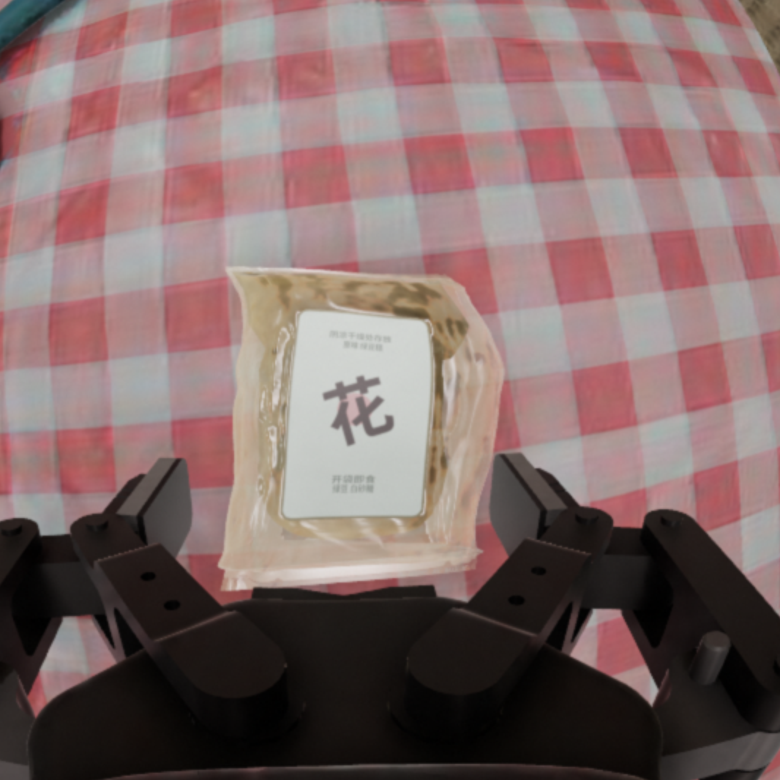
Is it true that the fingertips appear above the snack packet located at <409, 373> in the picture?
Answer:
no
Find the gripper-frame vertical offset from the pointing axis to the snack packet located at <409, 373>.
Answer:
2.5 cm up
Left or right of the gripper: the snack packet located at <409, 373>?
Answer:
right
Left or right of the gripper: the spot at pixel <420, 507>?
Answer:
right
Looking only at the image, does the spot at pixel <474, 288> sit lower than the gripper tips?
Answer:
no
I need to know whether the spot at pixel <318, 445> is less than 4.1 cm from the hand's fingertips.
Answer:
yes
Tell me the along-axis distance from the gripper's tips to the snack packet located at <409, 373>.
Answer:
3.0 cm
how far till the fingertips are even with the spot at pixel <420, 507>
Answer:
1.5 cm
